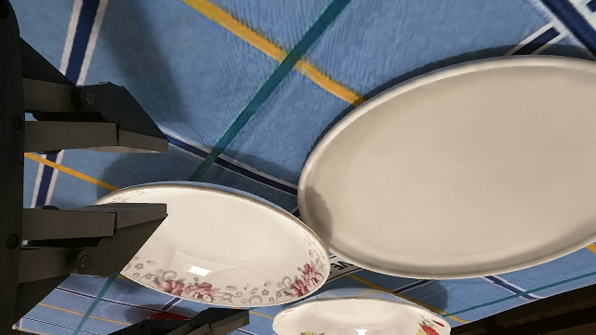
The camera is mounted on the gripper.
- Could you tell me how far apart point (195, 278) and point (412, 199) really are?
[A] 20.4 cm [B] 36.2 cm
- A
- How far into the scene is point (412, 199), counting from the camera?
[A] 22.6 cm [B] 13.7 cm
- A
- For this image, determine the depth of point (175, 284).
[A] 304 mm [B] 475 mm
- A
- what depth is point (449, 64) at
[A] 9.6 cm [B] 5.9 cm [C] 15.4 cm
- C
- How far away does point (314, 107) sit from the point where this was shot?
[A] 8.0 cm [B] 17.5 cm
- B
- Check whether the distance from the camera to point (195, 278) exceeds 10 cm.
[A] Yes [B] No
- A
